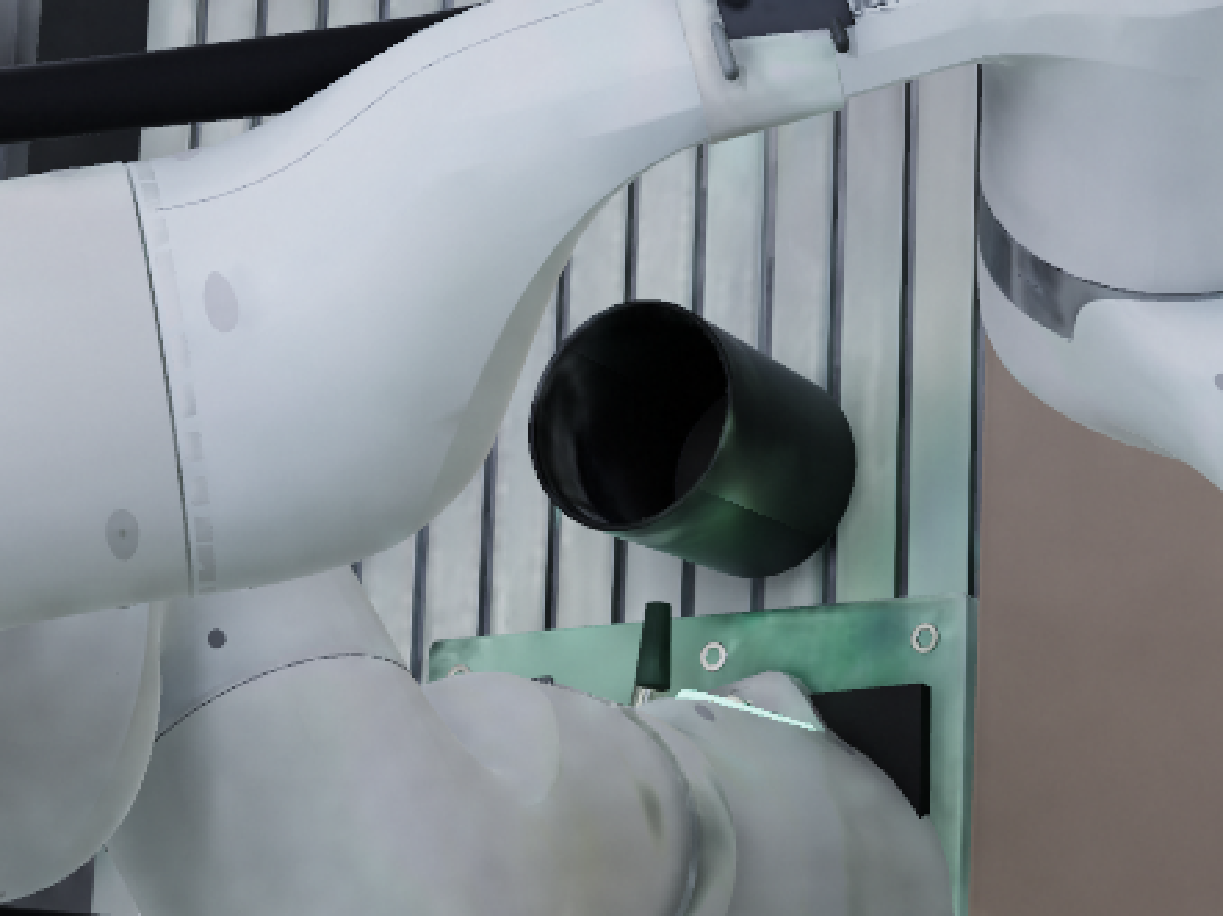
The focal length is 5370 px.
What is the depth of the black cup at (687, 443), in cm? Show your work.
Actual span: about 12.7 cm
Edges: (542, 371), (840, 520)
Apparent span = sqrt((840 - 542)^2 + (520 - 371)^2) = 333 px
Depth = focal length * actual span / apparent span = 5370 * 12.7 / 333 = 204.8 cm
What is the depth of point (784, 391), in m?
1.970
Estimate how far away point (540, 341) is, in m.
2.104
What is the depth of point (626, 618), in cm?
204.9
